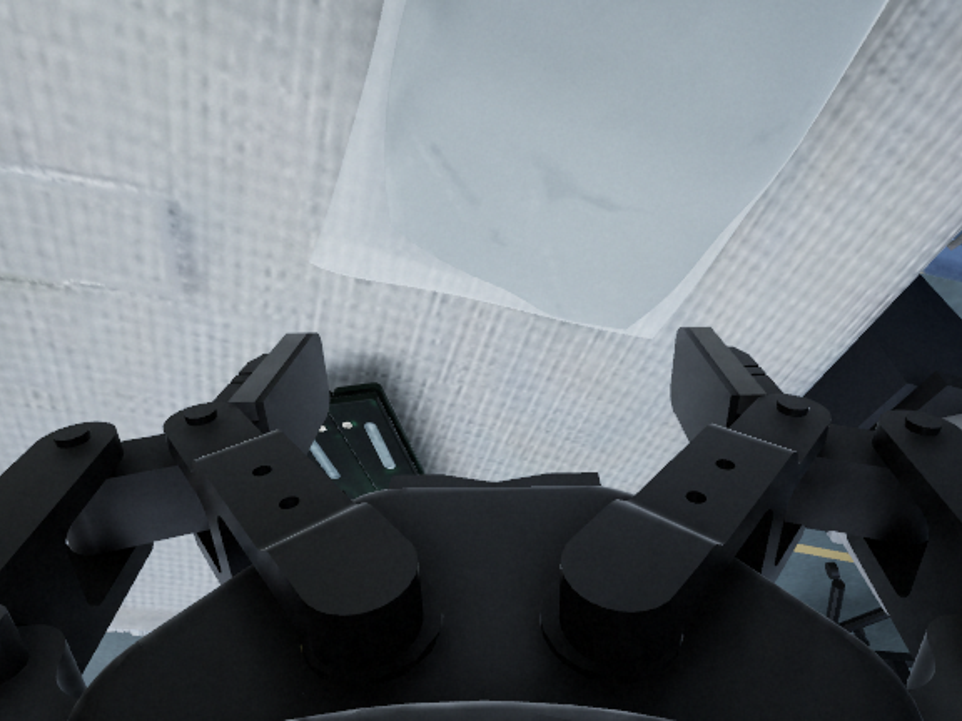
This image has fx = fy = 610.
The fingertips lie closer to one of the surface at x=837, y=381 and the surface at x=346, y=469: the surface at x=346, y=469.
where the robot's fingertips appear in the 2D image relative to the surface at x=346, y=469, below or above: Above.
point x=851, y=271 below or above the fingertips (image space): Above.
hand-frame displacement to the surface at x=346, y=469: 0.096 m left, 0.158 m down, 0.175 m forward.
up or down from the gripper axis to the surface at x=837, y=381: Down.
